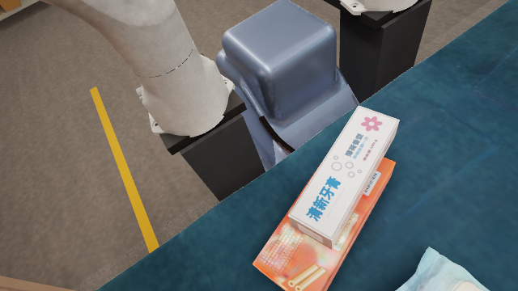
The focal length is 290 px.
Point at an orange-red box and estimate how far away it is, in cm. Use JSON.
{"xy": [294, 259], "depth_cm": 36.7}
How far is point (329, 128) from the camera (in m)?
0.52
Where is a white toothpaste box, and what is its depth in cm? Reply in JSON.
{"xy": [355, 158], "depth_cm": 38.1}
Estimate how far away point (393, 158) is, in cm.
45.8
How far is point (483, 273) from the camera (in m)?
0.35
